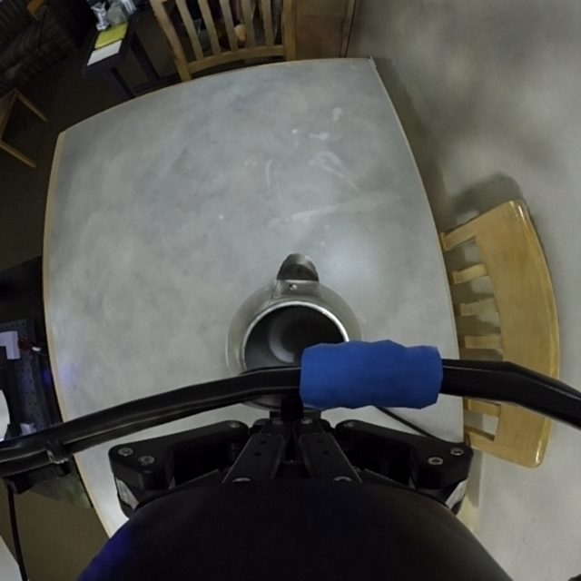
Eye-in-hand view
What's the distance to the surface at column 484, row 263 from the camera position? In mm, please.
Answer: ~395 millimeters
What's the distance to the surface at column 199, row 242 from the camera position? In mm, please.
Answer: ~442 millimeters
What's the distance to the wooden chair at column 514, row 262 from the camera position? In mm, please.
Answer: ~335 millimeters
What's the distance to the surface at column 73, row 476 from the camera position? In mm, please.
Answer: ~421 millimeters
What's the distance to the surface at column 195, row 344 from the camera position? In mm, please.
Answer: ~427 millimeters
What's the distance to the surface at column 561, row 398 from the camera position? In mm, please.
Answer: ~28 millimeters
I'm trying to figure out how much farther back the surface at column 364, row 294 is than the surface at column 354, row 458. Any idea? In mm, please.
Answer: ~328 millimeters
